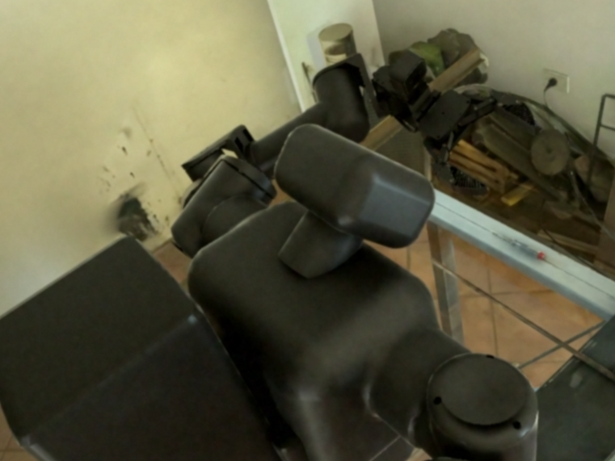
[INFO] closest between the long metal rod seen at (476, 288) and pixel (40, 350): pixel (40, 350)
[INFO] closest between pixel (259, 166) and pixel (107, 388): pixel (107, 388)
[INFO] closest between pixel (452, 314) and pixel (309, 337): pixel (309, 337)
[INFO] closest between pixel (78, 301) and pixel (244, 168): pixel (78, 301)
